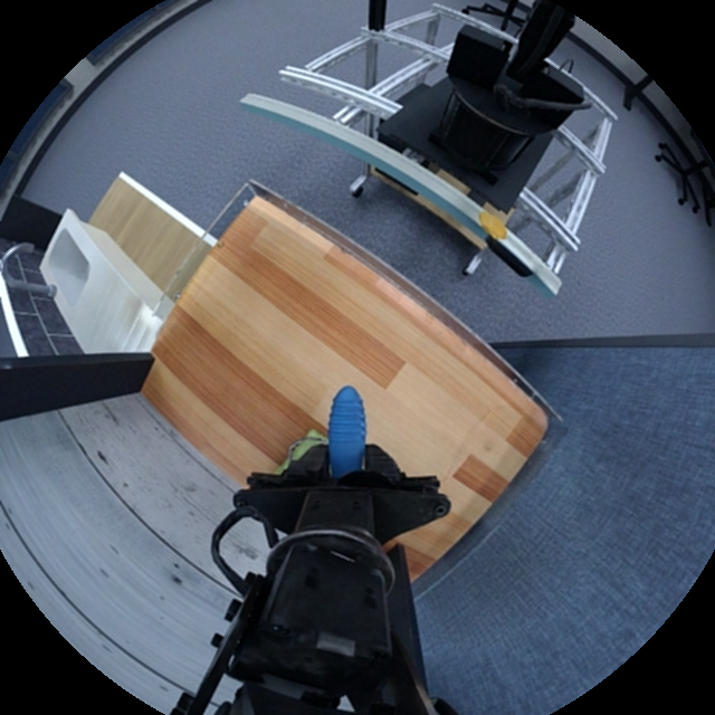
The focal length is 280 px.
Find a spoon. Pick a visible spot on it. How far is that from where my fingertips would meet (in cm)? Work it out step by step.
Where the fingertips would meet: at (347, 458), depth ≈ 17.5 cm
Spoon: at (350, 451), depth ≈ 16.1 cm
Forward = object depth - fingertip depth = 16.1 - 17.5 = -1.4 cm
Right of the fingertips ≈ 0.2 cm
Down from the fingertips ≈ -1.0 cm
Total distance = √(forward² + right² + down²) = √((-1.4)² + 0.2² + (-1.0)²) = 1.7 cm
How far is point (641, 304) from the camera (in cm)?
83.6
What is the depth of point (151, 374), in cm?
24.8
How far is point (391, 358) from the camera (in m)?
0.247
